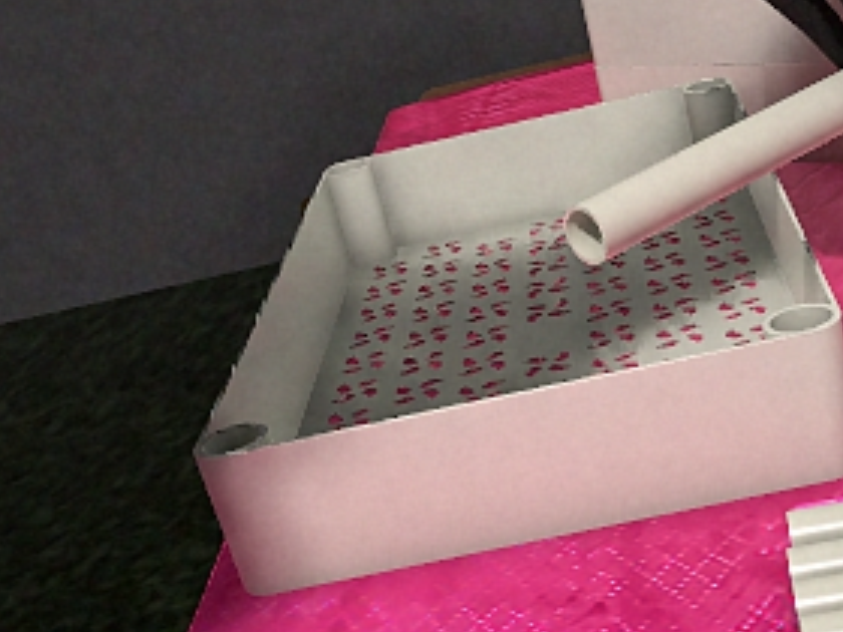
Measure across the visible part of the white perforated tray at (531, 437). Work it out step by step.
Actual size ≈ 22.6 cm
Edges: (220, 391), (821, 269)
Size in the image = √((821 - 220)² + (391 - 269)²) = 613 px
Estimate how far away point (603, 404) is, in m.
0.489
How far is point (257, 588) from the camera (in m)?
0.519
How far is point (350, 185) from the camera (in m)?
0.791
